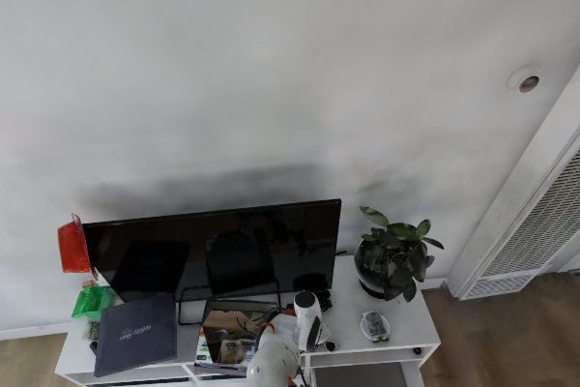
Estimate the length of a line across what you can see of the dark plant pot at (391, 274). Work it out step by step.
True span ≈ 31.0 cm
Edges: (385, 300), (402, 222)
Span in pixels = √((402 − 385)² + (300 − 222)²) = 80 px
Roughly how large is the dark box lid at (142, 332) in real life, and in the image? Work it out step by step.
True span ≈ 31.9 cm
Edges: (97, 343), (176, 325)
Span in pixels = √((176 − 97)² + (343 − 325)²) = 81 px
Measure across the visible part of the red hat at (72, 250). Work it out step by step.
True span ≈ 8.7 cm
Edges: (60, 254), (86, 246)
Span in pixels = √((86 − 60)² + (254 − 246)²) = 27 px
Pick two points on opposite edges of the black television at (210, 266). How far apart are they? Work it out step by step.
True span ≈ 94.5 cm
Edges: (104, 277), (335, 255)
Span in pixels = √((335 − 104)² + (277 − 255)²) = 232 px
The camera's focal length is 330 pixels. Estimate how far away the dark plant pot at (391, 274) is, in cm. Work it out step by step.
Depth = focal length × true span / span in pixels = 330 × 31.0 / 80 = 127.9 cm
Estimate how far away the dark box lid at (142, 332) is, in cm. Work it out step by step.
Depth = focal length × true span / span in pixels = 330 × 31.9 / 81 = 130.0 cm
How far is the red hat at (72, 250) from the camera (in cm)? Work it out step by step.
Depth = focal length × true span / span in pixels = 330 × 8.7 / 27 = 106.3 cm
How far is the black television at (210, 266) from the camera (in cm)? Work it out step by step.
Depth = focal length × true span / span in pixels = 330 × 94.5 / 232 = 134.4 cm
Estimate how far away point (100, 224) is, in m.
1.121
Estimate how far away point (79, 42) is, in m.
0.874
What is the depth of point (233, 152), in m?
1.188
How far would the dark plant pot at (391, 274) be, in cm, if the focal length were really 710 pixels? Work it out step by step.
Depth = focal length × true span / span in pixels = 710 × 31.0 / 80 = 275.1 cm
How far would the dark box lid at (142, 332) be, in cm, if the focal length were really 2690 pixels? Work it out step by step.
Depth = focal length × true span / span in pixels = 2690 × 31.9 / 81 = 1059.4 cm
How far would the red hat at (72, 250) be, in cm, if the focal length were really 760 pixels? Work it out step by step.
Depth = focal length × true span / span in pixels = 760 × 8.7 / 27 = 244.9 cm
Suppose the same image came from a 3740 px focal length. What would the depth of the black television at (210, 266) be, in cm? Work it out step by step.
Depth = focal length × true span / span in pixels = 3740 × 94.5 / 232 = 1523.4 cm
